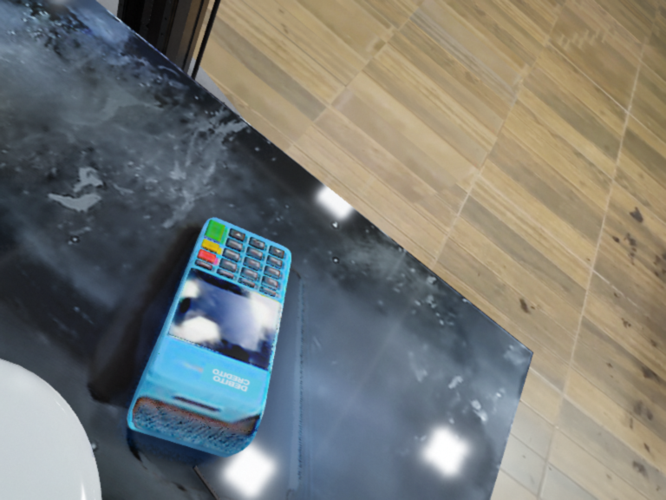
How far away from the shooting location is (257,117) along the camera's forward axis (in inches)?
68.23

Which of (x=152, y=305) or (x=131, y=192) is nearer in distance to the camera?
(x=152, y=305)

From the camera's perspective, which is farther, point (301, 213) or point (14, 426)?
point (301, 213)

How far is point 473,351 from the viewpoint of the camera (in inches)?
19.32

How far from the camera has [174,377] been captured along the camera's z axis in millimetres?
305

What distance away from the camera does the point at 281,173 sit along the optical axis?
0.482 m

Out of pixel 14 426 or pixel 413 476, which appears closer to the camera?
pixel 14 426

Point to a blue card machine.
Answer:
(210, 404)

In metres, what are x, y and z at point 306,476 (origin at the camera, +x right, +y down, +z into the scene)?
(-0.019, 0.159, 0.378)

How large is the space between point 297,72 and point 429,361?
1.622 meters

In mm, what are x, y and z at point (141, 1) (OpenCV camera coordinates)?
(-381, -494, 1066)

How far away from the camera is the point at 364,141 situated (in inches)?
74.81

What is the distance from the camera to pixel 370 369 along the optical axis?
1.432 ft

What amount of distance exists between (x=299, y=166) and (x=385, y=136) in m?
1.516

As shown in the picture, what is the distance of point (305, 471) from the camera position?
379mm

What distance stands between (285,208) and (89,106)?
0.177 m

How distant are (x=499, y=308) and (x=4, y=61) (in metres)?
1.680

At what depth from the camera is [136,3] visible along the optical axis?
3.497ft
